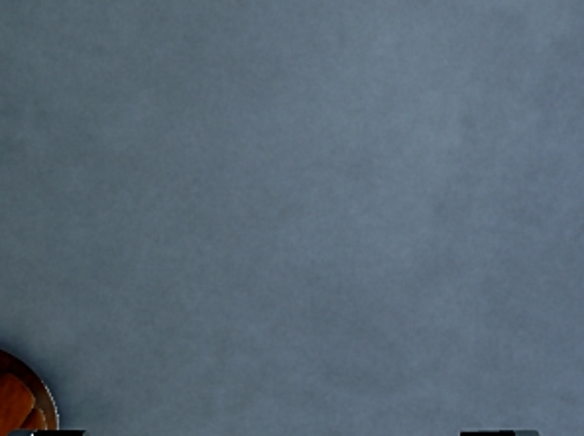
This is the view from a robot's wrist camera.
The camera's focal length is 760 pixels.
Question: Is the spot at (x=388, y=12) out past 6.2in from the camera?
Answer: Yes.

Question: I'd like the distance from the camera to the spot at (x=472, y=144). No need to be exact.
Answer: Somewhere near 9in.

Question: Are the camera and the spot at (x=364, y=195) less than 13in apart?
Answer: Yes.

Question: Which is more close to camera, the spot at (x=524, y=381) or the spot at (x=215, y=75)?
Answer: The closer one is the spot at (x=215, y=75).

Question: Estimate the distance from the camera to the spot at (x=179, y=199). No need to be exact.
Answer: About 10in from the camera.

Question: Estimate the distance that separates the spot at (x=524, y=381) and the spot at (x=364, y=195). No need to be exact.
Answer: My estimate is 4in.

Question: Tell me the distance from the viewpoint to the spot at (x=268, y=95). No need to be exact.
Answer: Somewhere near 9in.

